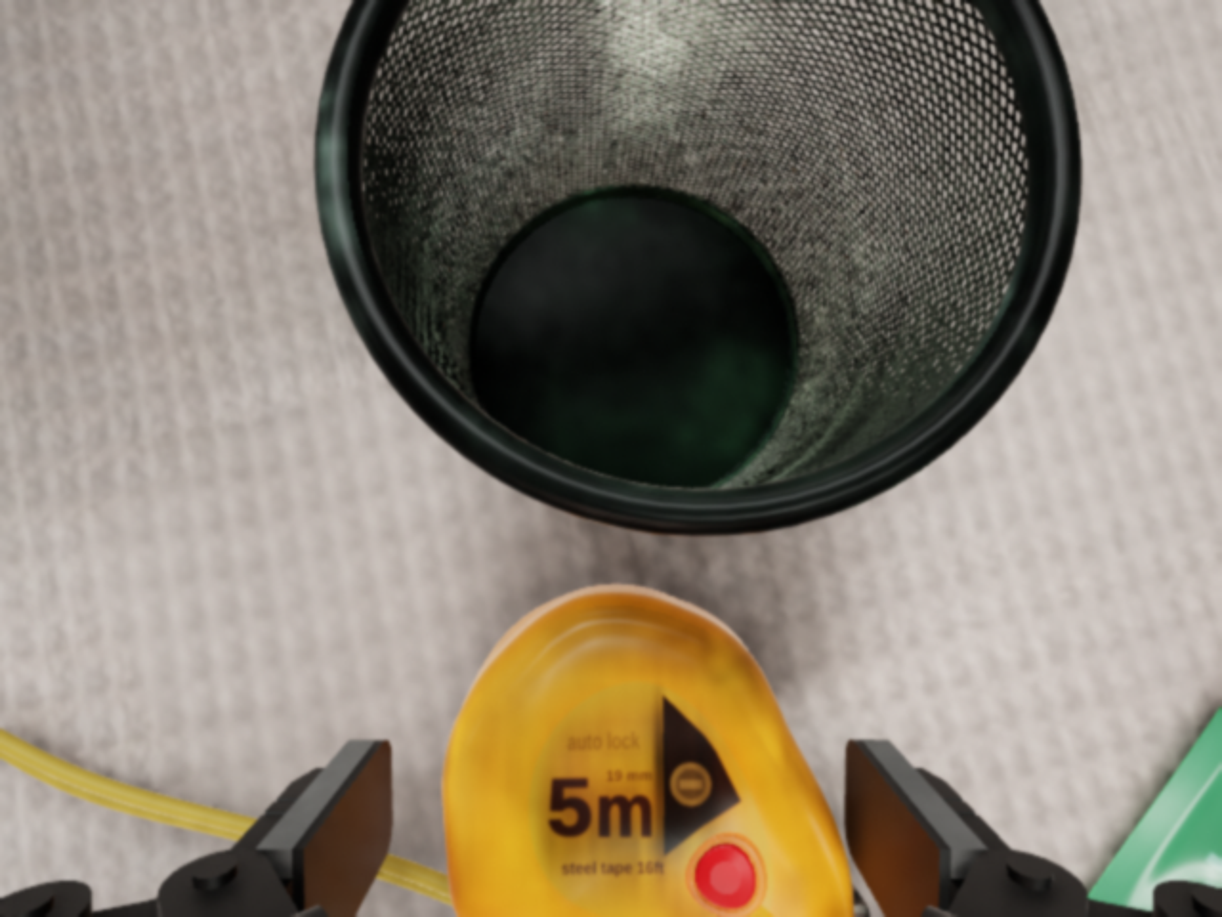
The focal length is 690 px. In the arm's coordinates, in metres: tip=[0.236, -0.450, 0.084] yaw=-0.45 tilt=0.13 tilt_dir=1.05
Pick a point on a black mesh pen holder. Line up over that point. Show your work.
Black mesh pen holder: at (673, 323)
Going straight down, the gripper lands at: (616, 740)
Gap right in the image: about 0.013 m
Gap up in the image: about 0.097 m
Image right, in the arm's axes = (cos(yaw), sin(yaw)) = (cos(-0.45), sin(-0.45)) = (0.900, -0.435)
Image up, in the arm's axes = (-sin(yaw), cos(yaw)) = (0.435, 0.900)
Move = gap right * image right + gap up * image up = 0.013 * (0.900, -0.435) + 0.097 * (0.435, 0.900) = (0.054, 0.082) m
Target = tip + move = (0.236, -0.450) + (0.054, 0.082) = (0.290, -0.368) m
Distance to move = sqrt(0.054^2 + 0.082^2) = 0.098 m
Lined up before moving (within 0.02 m)? 0.098 >= 0.02, so no
